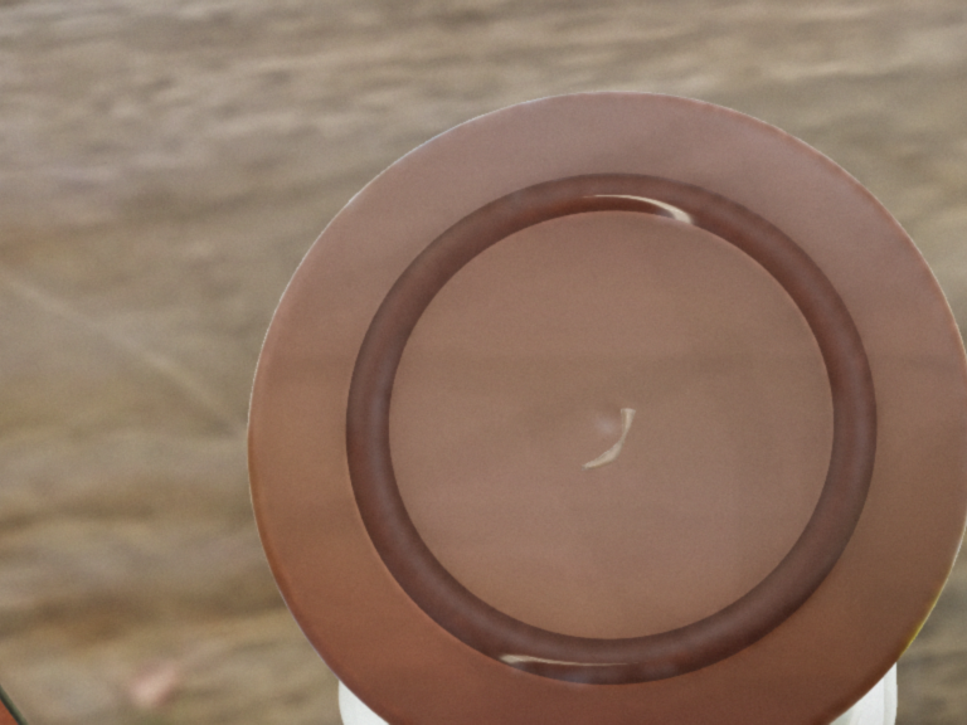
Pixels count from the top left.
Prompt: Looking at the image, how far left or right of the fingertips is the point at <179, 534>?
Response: Left 6.0cm.

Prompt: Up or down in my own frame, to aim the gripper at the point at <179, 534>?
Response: Down.

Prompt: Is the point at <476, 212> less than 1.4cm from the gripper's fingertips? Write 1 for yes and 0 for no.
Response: 0

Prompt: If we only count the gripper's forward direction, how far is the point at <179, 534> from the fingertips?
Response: 9.2cm.

